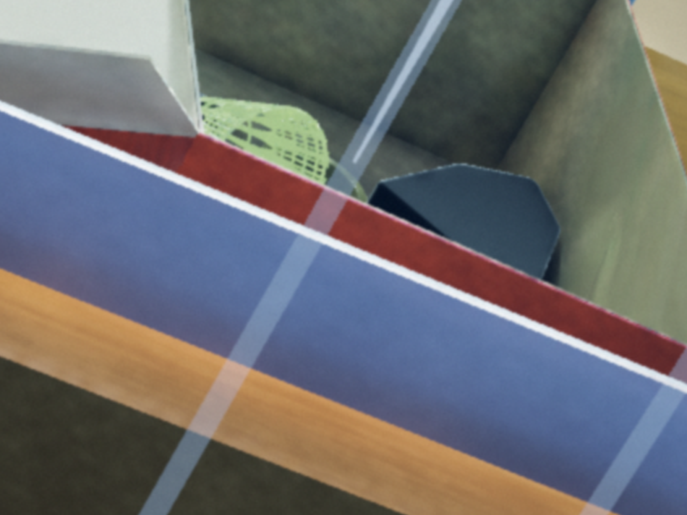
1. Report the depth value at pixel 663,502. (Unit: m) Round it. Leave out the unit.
1.2
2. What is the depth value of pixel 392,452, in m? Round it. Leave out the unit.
1.2
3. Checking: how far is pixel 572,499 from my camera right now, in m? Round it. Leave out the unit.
1.2
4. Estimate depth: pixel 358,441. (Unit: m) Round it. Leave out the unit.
1.2
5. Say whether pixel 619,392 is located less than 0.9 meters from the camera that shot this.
No
